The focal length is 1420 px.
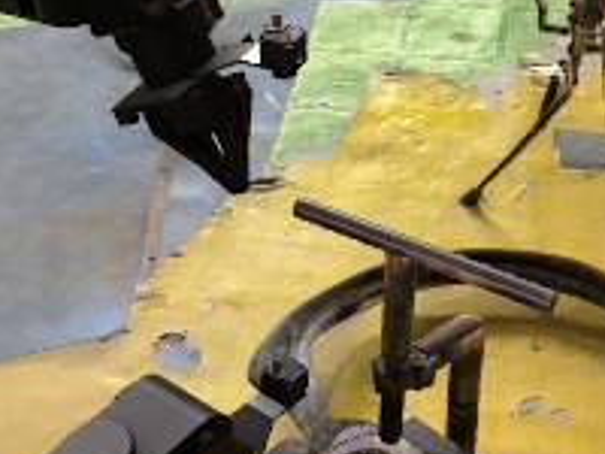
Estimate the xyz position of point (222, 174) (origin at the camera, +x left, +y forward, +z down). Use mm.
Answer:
(58, 1035, -38)

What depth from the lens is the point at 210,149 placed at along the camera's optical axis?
1038 millimetres

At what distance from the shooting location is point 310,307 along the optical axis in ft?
4.664

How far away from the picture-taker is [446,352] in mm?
1125

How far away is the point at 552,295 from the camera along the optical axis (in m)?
0.972

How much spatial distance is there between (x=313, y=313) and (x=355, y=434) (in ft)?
0.710

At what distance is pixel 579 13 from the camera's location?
4.620ft

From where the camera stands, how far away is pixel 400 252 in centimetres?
101.1

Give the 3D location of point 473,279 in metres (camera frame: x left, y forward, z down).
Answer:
(-0.120, 0.991, 0.037)

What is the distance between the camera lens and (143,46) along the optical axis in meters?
0.971

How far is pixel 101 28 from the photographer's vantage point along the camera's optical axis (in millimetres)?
968

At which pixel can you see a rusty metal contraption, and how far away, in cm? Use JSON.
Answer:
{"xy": [403, 367], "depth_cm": 110.2}
